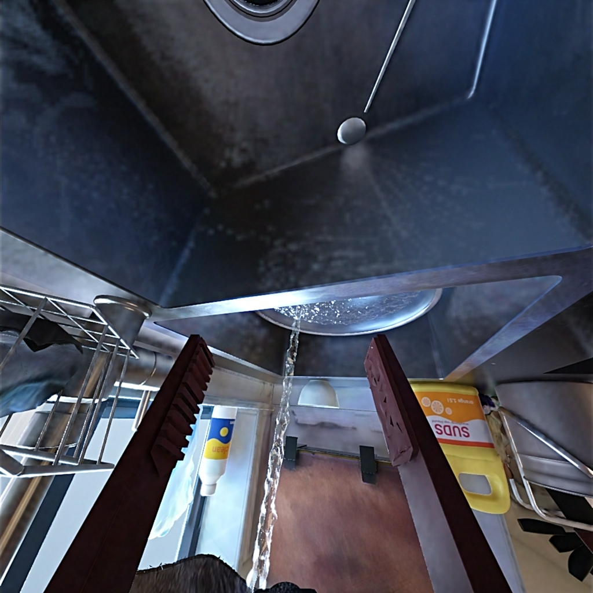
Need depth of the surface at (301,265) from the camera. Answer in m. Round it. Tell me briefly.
Approximately 0.18 m.
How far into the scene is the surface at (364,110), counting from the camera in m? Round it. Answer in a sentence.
It's 0.21 m away.
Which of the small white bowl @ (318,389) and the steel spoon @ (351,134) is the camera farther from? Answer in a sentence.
The small white bowl is more distant.
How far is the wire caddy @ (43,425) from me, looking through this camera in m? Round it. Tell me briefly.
About 0.15 m from the camera.
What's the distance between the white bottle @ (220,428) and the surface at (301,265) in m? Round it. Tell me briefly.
About 0.58 m.
